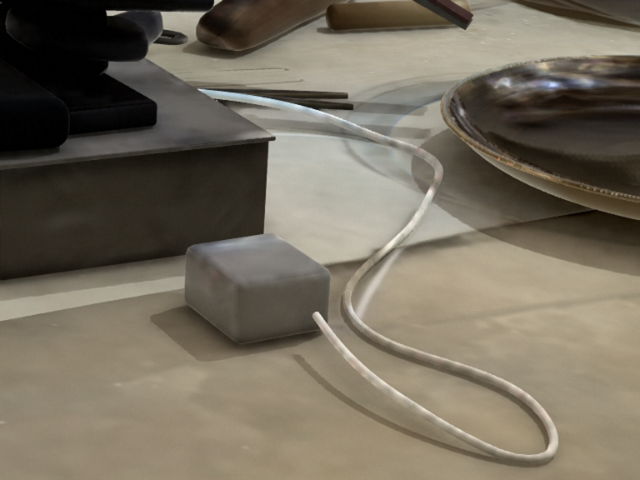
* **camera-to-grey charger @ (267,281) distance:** 0.93 m
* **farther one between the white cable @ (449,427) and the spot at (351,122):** the spot at (351,122)
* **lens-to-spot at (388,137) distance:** 1.24 m
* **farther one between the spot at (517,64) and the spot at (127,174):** the spot at (517,64)
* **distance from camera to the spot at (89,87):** 1.04 m
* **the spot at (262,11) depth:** 1.43 m
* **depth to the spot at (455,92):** 1.24 m
